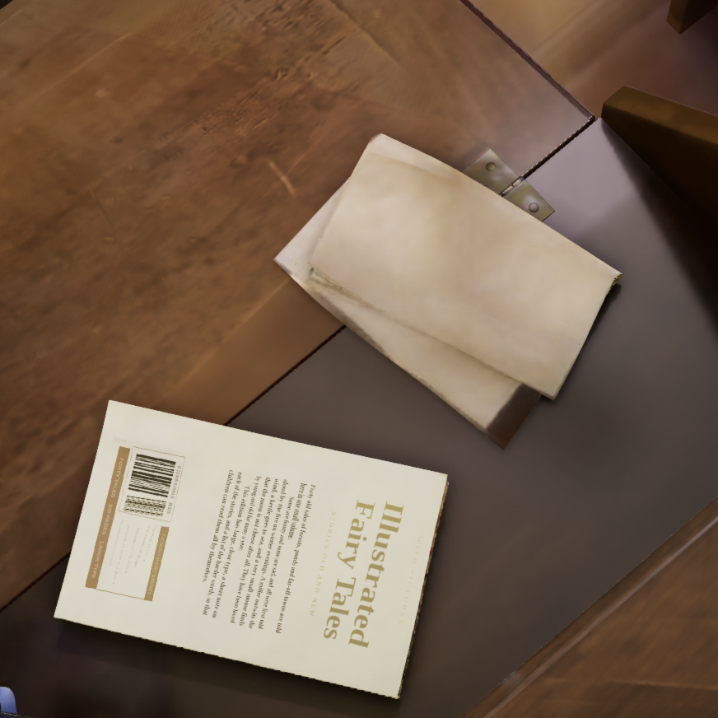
Looking through the camera, the beige paper at (472, 309) is about 98.6 cm away.
The camera is separated from pixel (170, 166) by 105.3 cm.
The straight-line distance between pixel (491, 702) and the beige paper at (472, 309) is 35.0 cm.
Pixel (308, 693) appears at a camera distance of 93.5 cm.
Pixel (286, 73) lies at roughly 106.4 cm from the camera.
From the lens, pixel (582, 561) is about 94.4 cm away.
